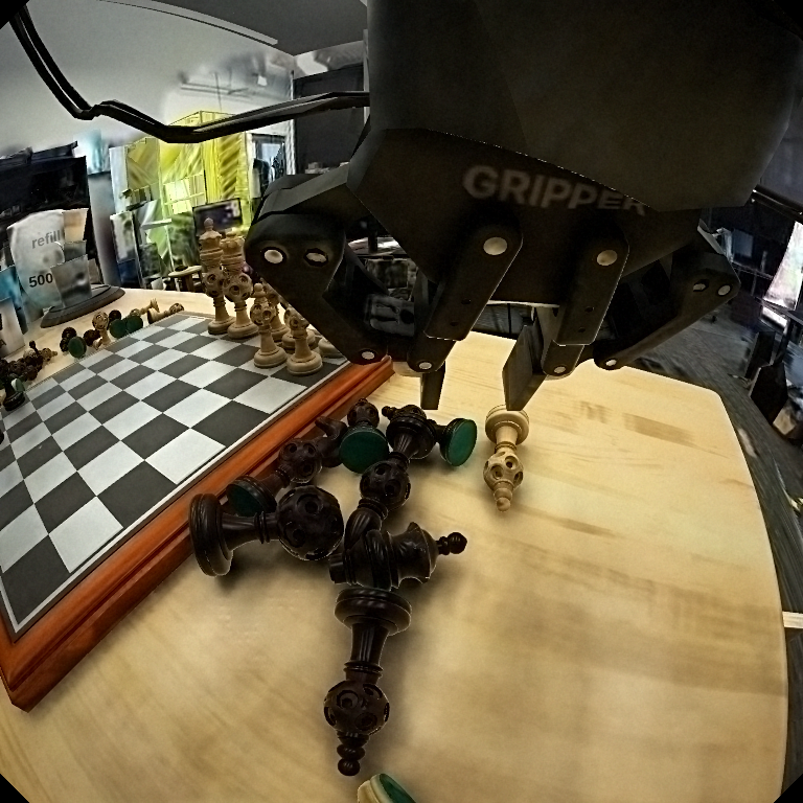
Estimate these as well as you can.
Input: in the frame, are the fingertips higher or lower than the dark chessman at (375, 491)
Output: higher
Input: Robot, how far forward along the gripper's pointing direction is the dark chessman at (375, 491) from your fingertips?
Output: 3.1 centimetres
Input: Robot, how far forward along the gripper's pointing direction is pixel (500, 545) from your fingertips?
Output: 3.3 centimetres
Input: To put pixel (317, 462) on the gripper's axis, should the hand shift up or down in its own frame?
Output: down
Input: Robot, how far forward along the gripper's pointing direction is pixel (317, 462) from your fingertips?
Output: 4.9 centimetres
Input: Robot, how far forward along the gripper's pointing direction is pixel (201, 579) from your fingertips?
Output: 2.2 centimetres
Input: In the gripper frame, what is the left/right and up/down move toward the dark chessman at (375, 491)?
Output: left: 4.2 centimetres and down: 3.8 centimetres
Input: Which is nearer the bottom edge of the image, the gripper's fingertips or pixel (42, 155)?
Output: the gripper's fingertips
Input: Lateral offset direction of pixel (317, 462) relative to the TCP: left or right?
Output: left
